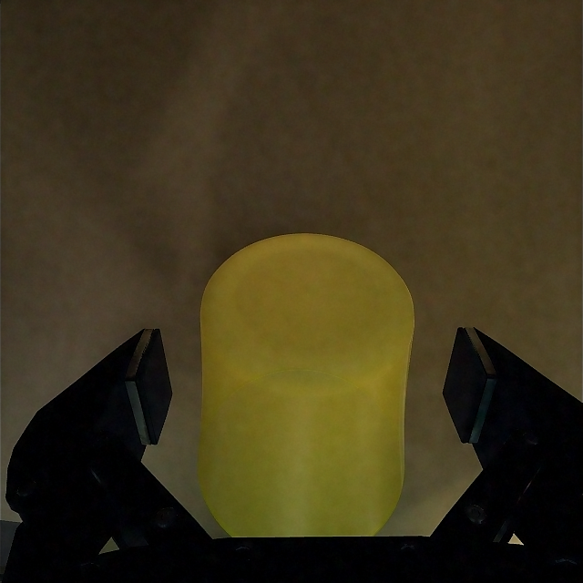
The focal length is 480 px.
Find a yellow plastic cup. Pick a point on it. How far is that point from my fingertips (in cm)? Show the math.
Where the fingertips would meet: at (307, 335), depth: about 16.2 cm
Yellow plastic cup: at (339, 311), depth: about 12.0 cm
Forward = object depth - fingertip depth = 12.0 - 16.2 = -4.2 cm
Right of the fingertips: about 0.6 cm
Down from the fingertips: about -1.0 cm
Total distance = sqrt(forward^2 + right^2 + down^2) = sqrt((-4.2)^2 + 0.6^2 + (-1.0)^2) = 4.4 cm
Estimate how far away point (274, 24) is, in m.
0.098
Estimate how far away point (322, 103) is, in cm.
11.4
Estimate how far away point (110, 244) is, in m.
0.133
